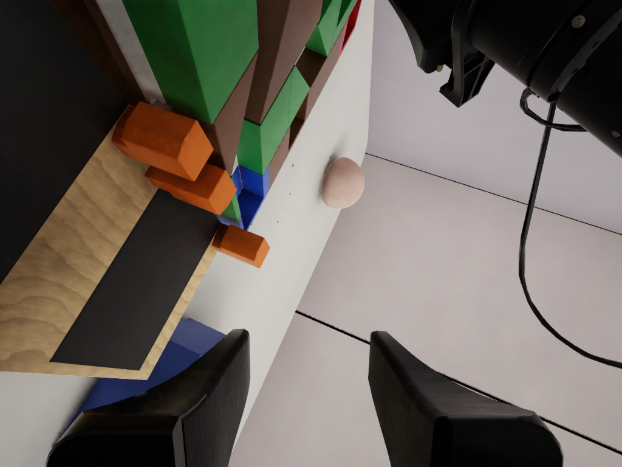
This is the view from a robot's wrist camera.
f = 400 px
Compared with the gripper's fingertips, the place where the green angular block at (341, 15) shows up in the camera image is higher.
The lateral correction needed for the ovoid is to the right.
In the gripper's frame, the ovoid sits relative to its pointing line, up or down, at 0.7 cm up.
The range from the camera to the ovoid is 50.4 cm.
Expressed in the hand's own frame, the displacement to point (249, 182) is 3.4 cm left, 5.4 cm up and 9.1 cm forward.
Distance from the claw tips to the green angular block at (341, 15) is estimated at 18.6 cm.
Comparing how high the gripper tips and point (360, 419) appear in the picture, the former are higher.
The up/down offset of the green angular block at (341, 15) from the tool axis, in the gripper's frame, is 14.5 cm up.
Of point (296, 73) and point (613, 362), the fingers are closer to point (296, 73).
